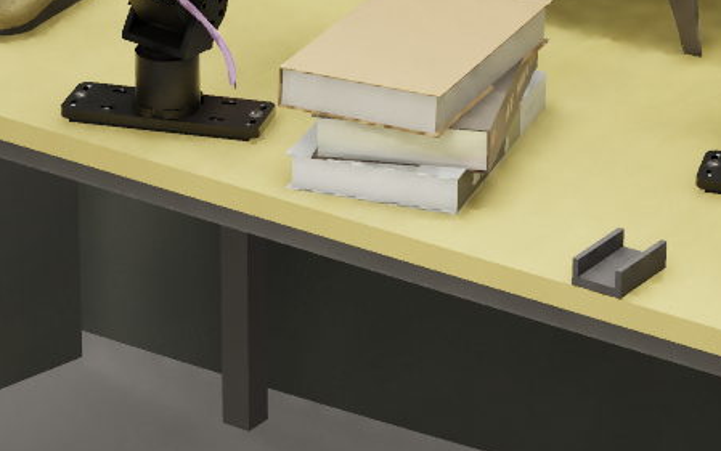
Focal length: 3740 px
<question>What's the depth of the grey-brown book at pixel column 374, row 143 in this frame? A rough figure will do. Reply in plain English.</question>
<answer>That's 3.4 m.</answer>
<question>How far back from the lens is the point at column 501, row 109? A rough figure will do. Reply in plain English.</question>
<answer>It's about 3.5 m away.</answer>
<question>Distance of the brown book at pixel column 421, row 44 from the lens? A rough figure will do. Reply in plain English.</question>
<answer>I'd estimate 3.5 m.</answer>
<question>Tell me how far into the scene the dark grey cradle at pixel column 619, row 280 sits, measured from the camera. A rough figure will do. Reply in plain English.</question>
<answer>Maybe 3.3 m.</answer>
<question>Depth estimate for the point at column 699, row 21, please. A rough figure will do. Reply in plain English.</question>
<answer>3.8 m or so.</answer>
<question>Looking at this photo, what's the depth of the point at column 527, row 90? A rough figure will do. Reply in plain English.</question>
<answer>Roughly 3.6 m from the viewpoint.</answer>
